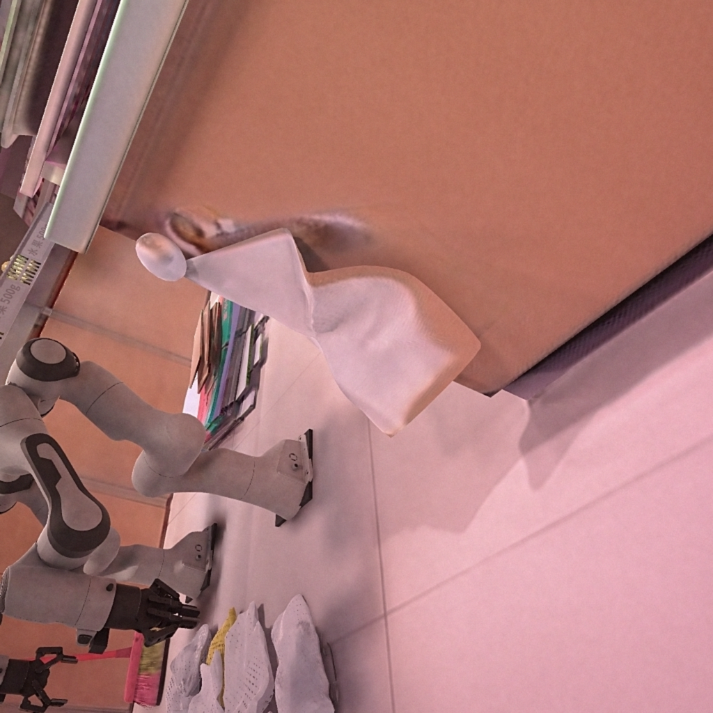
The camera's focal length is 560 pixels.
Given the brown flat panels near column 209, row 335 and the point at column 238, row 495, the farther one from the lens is the brown flat panels near column 209, row 335.
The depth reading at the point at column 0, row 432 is 1.08 m.
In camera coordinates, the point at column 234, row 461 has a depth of 1.33 m.
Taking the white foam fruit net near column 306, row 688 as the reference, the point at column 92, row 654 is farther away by 0.71 m.
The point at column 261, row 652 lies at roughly 1.25 m from the camera.
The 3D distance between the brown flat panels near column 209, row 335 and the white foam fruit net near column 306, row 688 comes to 1.43 m.
